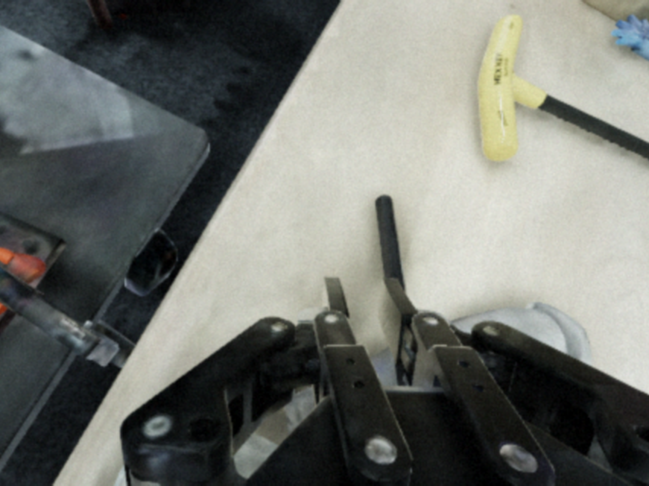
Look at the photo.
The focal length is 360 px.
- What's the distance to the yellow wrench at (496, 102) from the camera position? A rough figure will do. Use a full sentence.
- The yellow wrench at (496, 102) is at a depth of 25 centimeters.
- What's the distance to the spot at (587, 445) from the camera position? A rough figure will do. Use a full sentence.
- The spot at (587, 445) is at a depth of 10 centimeters.
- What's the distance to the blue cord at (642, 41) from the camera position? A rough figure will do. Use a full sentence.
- The blue cord at (642, 41) is at a depth of 34 centimeters.
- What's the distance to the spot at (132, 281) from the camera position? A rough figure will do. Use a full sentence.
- The spot at (132, 281) is at a depth of 28 centimeters.
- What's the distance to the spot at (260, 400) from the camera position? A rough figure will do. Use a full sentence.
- The spot at (260, 400) is at a depth of 11 centimeters.
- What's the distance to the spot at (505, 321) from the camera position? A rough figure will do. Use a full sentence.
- The spot at (505, 321) is at a depth of 19 centimeters.
